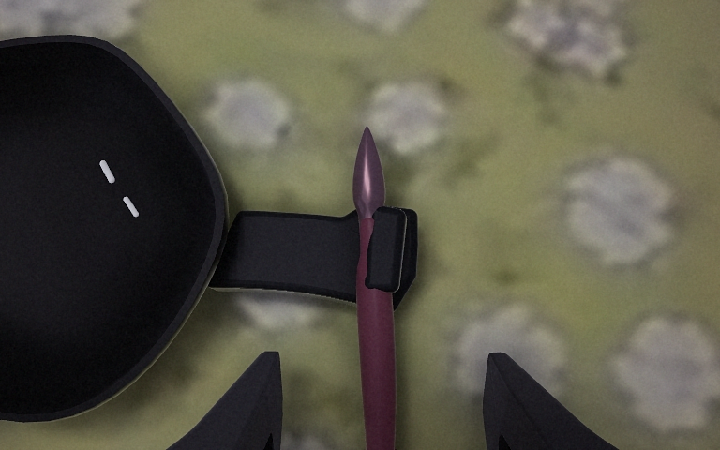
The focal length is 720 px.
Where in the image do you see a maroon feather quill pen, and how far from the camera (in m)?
[377,376], 0.131 m

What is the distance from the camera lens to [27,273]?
0.145 m

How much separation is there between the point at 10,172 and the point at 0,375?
4.1 cm

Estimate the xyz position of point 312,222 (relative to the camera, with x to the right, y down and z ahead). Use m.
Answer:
(-0.009, 0.000, 0.140)

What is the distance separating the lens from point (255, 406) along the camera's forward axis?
0.342ft

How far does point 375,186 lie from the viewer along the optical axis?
0.439 feet

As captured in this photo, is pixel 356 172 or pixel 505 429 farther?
pixel 356 172

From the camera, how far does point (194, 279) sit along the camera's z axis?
5.33 inches

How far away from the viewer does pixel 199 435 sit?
9.5cm

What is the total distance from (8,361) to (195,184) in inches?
1.92

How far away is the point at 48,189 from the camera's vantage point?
148mm

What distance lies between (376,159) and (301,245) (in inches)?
0.86

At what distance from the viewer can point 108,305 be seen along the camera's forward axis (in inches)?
5.64

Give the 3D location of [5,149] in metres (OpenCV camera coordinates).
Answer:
(-0.073, -0.015, 0.147)

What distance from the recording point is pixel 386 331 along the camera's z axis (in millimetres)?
132

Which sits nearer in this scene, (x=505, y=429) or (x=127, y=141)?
(x=505, y=429)

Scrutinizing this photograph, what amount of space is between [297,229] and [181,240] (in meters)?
0.024
